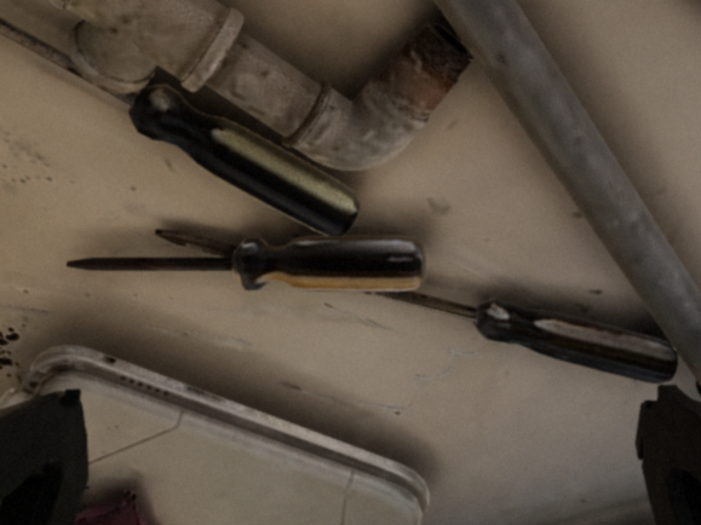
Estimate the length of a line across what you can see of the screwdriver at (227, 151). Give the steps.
True span ≈ 2.1 cm
Endpoints: (214, 176), (242, 125)
Span in pixels = √((242 - 214)² + (176 - 125)²) = 58 px
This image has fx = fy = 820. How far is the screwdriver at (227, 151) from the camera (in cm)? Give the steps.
Depth = focal length · true span / span in pixels = 820 · 2.1 / 58 = 29.7 cm
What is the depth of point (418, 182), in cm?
32.8
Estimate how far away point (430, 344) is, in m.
0.38
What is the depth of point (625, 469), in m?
0.43
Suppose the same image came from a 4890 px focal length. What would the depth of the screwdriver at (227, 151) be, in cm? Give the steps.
Depth = focal length · true span / span in pixels = 4890 · 2.1 / 58 = 177.1 cm
